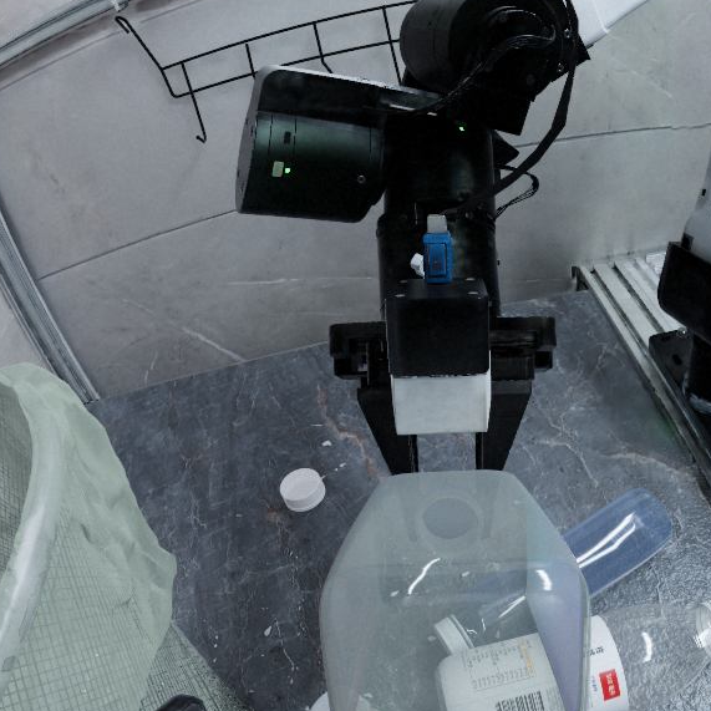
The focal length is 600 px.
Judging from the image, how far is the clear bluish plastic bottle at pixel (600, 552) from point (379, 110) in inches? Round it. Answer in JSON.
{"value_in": 12}
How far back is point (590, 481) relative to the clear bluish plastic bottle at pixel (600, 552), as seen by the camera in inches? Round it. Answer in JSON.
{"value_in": 4}
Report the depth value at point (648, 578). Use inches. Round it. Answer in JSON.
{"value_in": 15}
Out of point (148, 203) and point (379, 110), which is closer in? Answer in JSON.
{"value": "point (379, 110)"}
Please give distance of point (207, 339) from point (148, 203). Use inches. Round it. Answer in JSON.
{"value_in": 8}
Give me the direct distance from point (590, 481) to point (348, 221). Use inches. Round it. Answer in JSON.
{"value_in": 12}
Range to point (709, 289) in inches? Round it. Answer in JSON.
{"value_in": 15}
